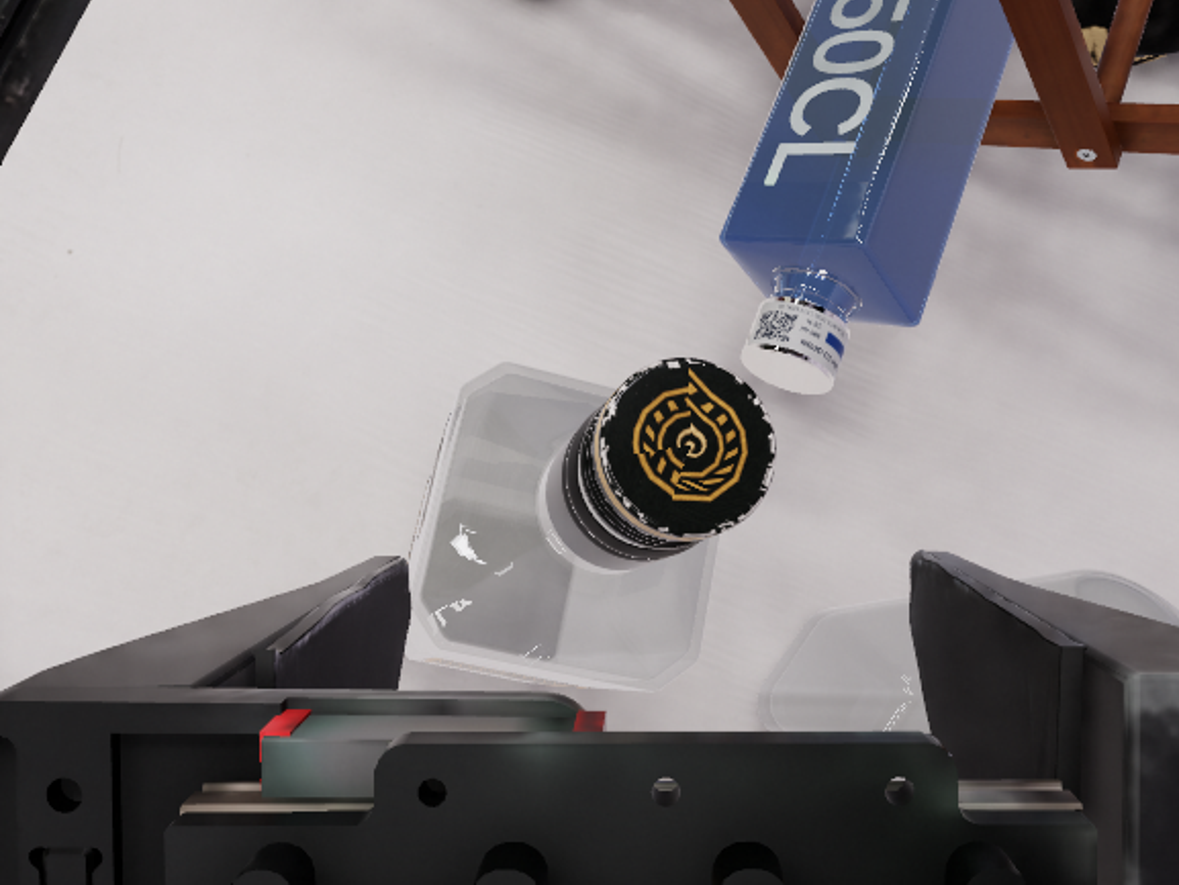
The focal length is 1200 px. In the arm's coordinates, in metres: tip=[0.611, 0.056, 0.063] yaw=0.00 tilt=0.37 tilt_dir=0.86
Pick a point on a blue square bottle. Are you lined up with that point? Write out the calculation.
Blue square bottle: pixel (873, 62)
Going straight down, the gripper lands at: (592, 651)
Gap right in the picture ≈ 0.119 m
Gap up in the picture ≈ 0.208 m
Picture right, in the arm's axes = (cos(yaw), sin(yaw)) = (cos(0.00), sin(0.00)) = (1.000, 0.000)
Picture up, in the arm's axes = (-sin(yaw), cos(yaw)) = (0.000, 1.000)
Move = gap right × picture right + gap up × picture up = 0.119 × (1.000, 0.000) + 0.208 × (0.000, 1.000) = (0.119, 0.208) m
Goal = tip + move = (0.611, 0.056) + (0.119, 0.208) = (0.730, 0.264) m
Distance to move = √(0.119² + 0.208²) = 0.240 m
Lined up (within 0.02 m)? 0.240 ≥ 0.02, so no
